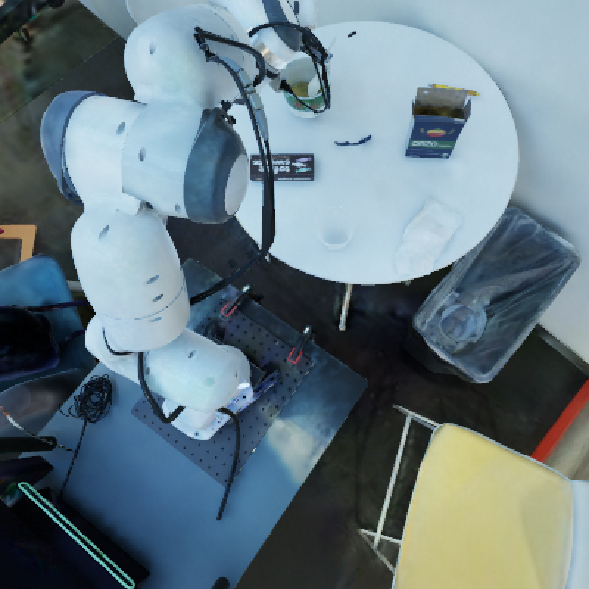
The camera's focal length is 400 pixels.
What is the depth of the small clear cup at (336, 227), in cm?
92.7
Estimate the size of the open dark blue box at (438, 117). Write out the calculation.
Actual size ≈ 16.4 cm
Opposite edges: (436, 157), (440, 88)
Size in pixels = √((440 - 436)² + (157 - 88)²) = 69 px
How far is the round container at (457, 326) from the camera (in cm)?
170.5
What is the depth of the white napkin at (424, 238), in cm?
97.7
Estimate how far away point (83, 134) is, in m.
0.395
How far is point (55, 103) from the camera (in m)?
0.402
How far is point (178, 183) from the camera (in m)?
0.401
